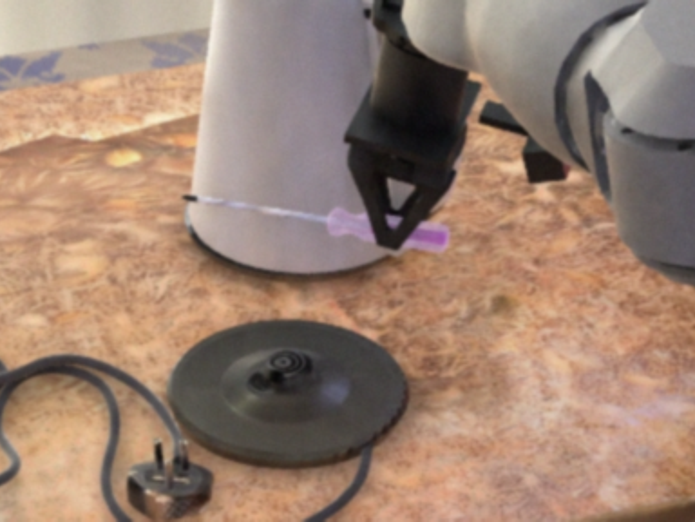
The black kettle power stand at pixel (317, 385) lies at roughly 179 centimeters from the camera.
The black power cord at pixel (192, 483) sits 171 centimeters from the camera.
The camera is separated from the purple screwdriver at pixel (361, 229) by 179 centimeters.
